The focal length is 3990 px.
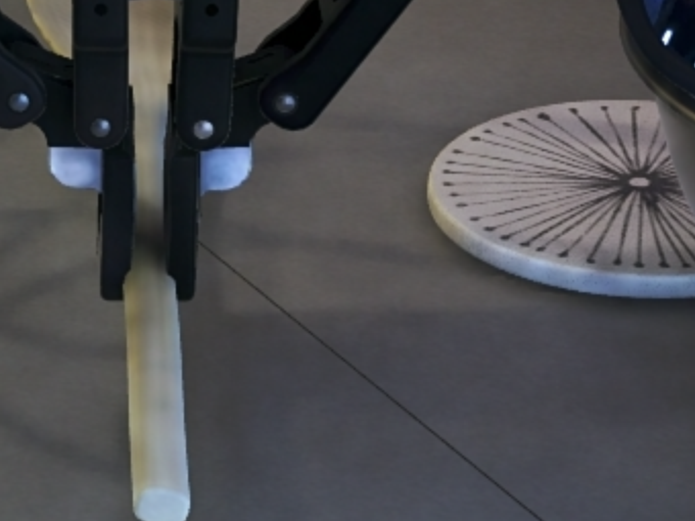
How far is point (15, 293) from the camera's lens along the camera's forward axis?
94.4 centimetres

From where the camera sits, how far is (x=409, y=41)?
1.09 m

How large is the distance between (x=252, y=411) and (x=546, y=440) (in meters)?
0.07

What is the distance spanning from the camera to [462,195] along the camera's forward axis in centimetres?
98.1

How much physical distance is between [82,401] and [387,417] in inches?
2.70

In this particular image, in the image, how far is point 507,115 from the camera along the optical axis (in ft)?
3.36

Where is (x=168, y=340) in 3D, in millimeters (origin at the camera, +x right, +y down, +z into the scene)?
(-39, 17, 870)

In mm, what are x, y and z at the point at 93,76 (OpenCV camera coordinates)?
(-56, -40, 876)

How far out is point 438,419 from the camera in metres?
0.89

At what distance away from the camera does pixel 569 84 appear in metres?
1.06

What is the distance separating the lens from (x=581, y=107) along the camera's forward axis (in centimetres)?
103.0

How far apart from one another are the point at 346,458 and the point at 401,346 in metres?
0.06

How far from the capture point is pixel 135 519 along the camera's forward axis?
2.781ft

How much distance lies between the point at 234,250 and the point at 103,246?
0.08 meters

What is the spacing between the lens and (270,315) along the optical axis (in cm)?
93.6

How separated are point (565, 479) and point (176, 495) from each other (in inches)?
3.94

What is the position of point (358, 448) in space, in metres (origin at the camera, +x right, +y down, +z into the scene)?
(0.002, 0.041, 0.878)

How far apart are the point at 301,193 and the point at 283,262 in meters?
0.04

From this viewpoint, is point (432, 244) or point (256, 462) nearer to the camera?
point (256, 462)
